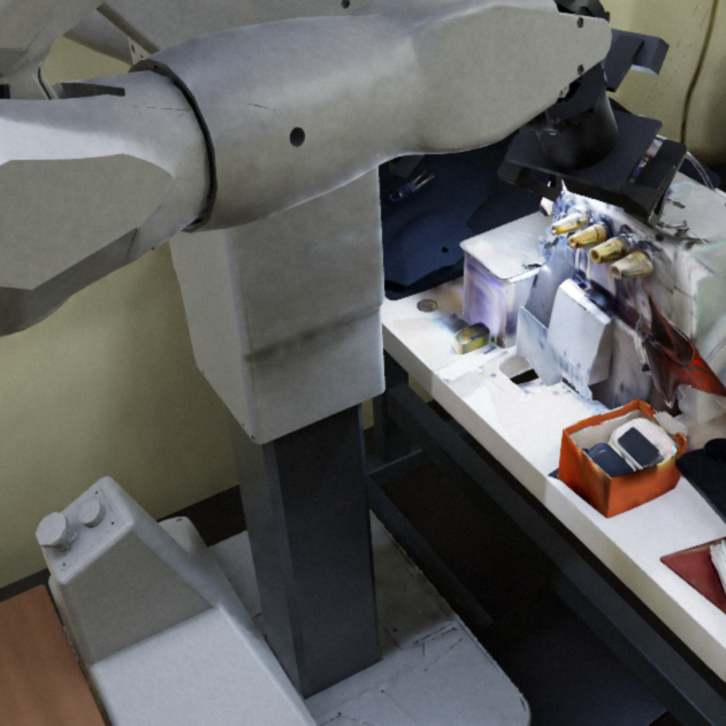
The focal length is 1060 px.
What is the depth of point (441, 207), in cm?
131.0
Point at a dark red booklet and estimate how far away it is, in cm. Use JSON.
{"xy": [688, 567], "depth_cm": 89.7}
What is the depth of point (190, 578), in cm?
120.6
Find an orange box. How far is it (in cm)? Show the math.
Pixel: (667, 475)
Edges: (562, 482), (687, 432)
Size in the image = √((687 - 562)² + (482 - 432)²) = 135 px
Real size ≈ 11.9 cm
Depth = focal length × real size / size in the image = 1060 × 11.9 / 135 = 93.4 cm
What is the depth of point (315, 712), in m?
1.393
